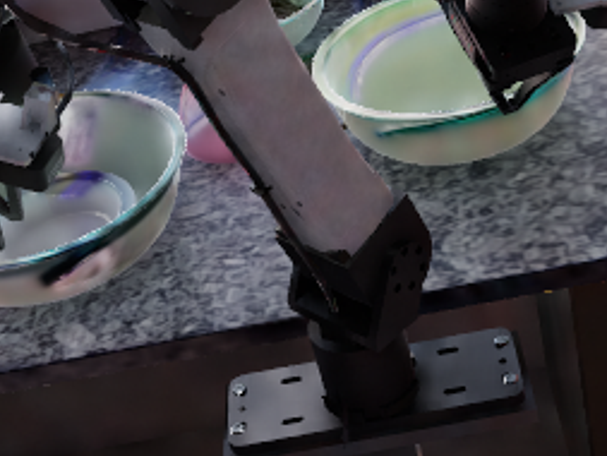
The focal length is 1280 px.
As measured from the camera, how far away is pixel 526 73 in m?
0.89

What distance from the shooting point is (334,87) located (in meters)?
1.14

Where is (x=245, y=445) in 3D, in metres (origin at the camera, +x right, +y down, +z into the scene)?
(-0.038, 0.144, 0.847)

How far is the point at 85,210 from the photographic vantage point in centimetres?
115.4

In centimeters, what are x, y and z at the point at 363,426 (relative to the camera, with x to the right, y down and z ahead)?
(3.9, 13.0, 83.9)

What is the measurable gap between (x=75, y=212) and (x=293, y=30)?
11.82 inches

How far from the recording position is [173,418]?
1855 millimetres

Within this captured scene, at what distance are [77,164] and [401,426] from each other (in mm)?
486

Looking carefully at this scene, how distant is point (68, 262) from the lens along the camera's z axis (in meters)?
0.99

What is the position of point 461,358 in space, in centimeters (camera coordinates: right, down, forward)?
(10.8, 8.9, 86.7)

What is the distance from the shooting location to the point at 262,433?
852 millimetres

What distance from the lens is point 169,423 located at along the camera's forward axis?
186.0 centimetres

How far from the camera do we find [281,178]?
2.382ft

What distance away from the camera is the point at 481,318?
176.0 cm

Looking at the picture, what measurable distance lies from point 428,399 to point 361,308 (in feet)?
0.26
